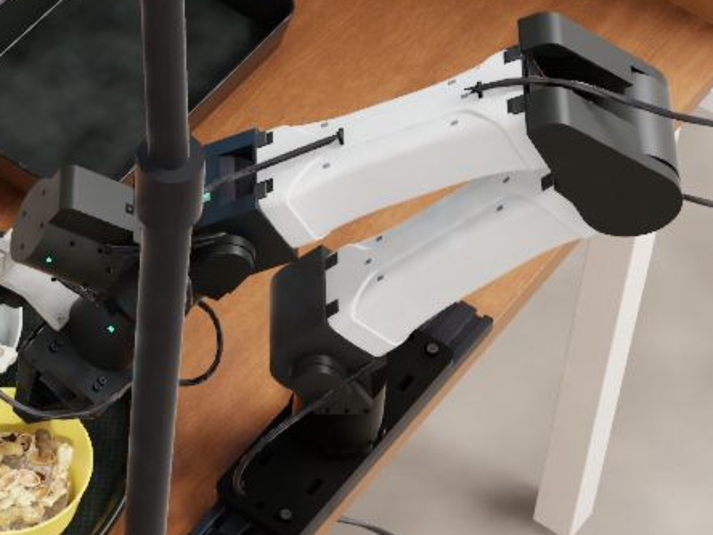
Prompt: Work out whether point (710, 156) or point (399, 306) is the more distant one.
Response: point (710, 156)

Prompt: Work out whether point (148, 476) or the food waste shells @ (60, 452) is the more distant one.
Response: the food waste shells @ (60, 452)

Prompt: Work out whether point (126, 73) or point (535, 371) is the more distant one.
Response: point (535, 371)

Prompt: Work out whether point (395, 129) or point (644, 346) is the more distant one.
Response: point (644, 346)

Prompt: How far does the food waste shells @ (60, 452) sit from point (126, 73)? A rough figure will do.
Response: 0.4 metres

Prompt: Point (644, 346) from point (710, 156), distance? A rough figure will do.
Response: 0.3 metres

